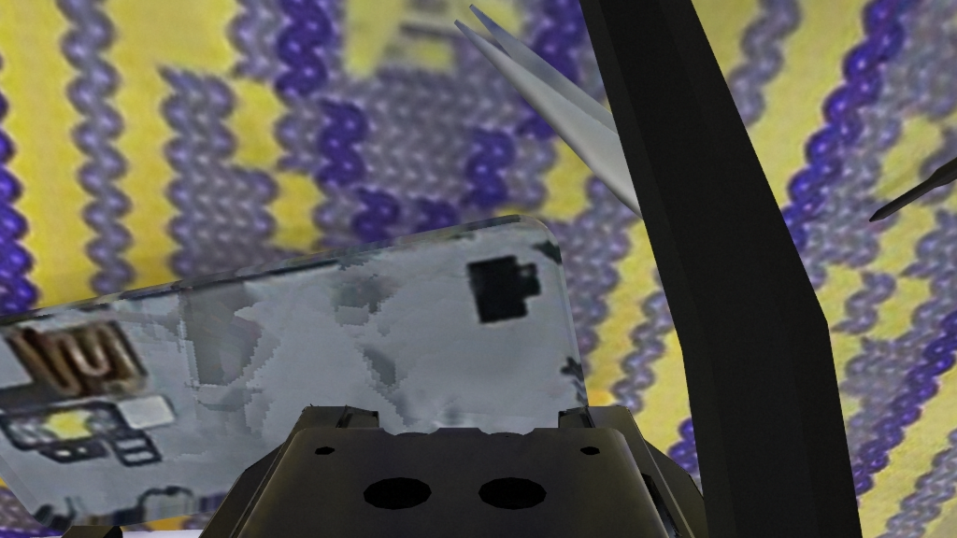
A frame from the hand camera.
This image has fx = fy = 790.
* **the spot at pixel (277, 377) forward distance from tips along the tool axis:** 4 centimeters
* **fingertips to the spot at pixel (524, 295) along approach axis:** 3 centimeters
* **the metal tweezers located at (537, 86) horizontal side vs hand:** Right
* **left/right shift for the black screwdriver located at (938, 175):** 10 centimeters right
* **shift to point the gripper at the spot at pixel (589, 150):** 3 centimeters right, 6 centimeters up
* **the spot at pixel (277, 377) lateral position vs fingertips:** 5 centimeters left
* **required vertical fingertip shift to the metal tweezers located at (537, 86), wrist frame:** 7 centimeters up
